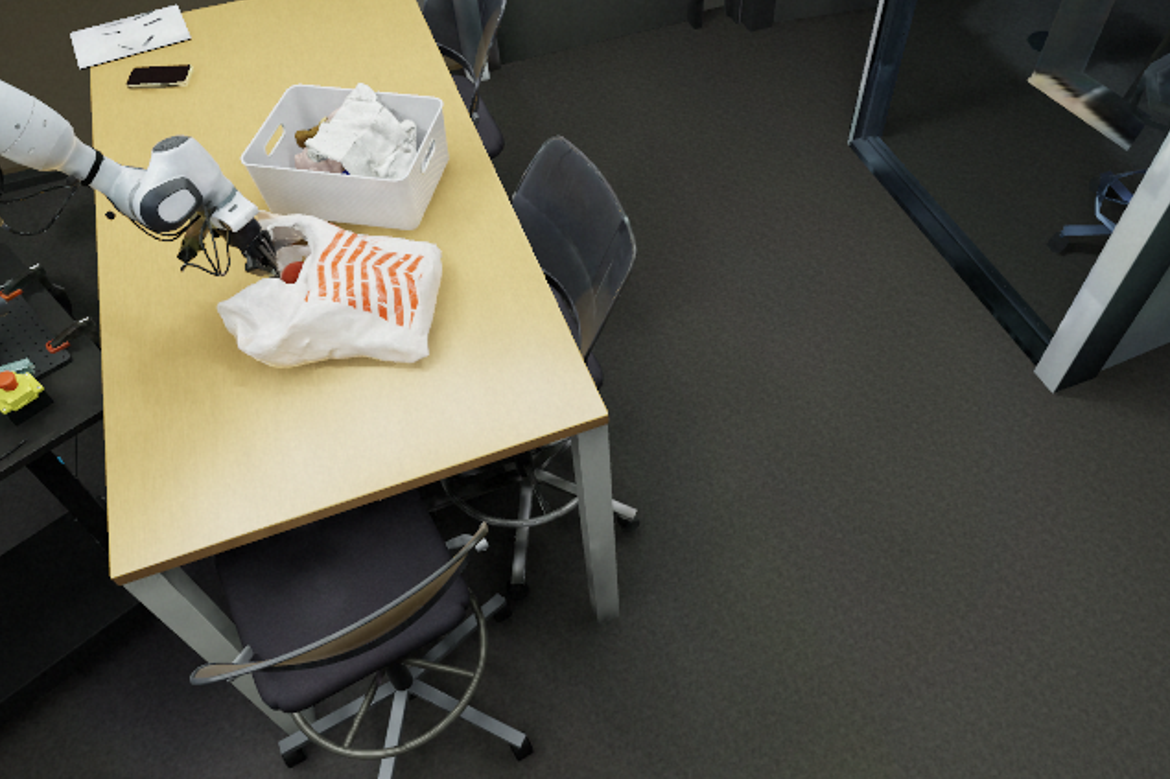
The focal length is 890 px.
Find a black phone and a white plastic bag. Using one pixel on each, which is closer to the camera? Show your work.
Black phone: at (179, 74), depth: about 238.7 cm
White plastic bag: at (345, 297), depth: about 173.4 cm
Depths: 173.4 < 238.7
Closer to the camera: white plastic bag
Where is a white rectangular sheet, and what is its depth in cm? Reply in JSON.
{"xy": [111, 34], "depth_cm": 253.3}
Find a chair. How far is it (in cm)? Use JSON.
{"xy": [363, 595], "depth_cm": 175.1}
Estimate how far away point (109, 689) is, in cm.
240.2
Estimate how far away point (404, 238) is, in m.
2.008
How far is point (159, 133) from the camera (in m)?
2.261
